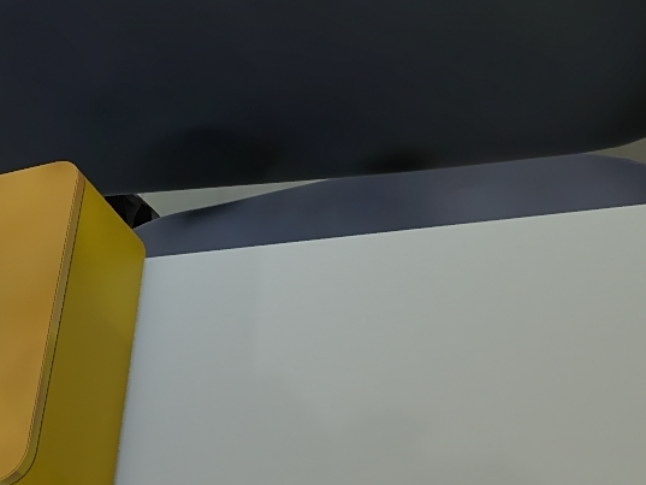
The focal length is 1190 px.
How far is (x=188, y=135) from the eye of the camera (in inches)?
42.27

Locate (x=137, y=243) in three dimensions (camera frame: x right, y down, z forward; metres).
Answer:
(-0.122, 0.001, 0.779)

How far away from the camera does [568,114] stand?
97.1 centimetres

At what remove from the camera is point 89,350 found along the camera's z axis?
0.70 meters

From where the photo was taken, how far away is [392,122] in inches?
39.47

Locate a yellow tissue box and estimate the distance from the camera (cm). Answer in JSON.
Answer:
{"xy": [82, 417], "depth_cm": 67.7}

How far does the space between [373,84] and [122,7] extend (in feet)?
0.71

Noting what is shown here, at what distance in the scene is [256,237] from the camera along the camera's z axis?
1148 mm

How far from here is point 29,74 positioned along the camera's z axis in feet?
3.46

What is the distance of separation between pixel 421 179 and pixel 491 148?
102 millimetres

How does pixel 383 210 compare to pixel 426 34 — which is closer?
pixel 426 34

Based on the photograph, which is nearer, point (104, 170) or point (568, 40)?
point (568, 40)

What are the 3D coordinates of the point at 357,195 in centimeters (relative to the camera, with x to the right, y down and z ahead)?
(3.2, -4.4, 112.1)

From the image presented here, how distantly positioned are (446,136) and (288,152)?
0.14m

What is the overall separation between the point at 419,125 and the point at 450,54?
0.277ft

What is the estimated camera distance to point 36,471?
0.63m

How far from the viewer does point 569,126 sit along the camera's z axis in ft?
3.22
